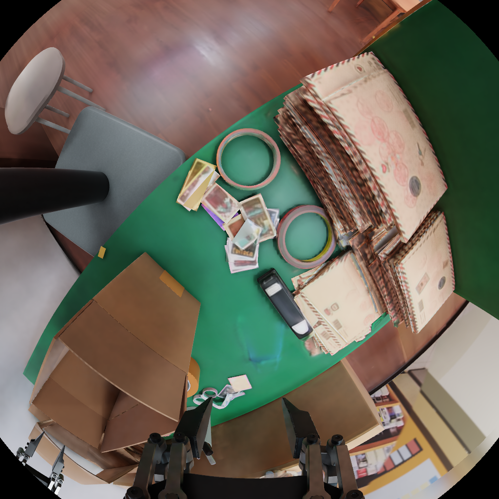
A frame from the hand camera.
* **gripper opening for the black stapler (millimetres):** 30
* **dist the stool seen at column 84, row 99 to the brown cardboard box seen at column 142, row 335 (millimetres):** 1100
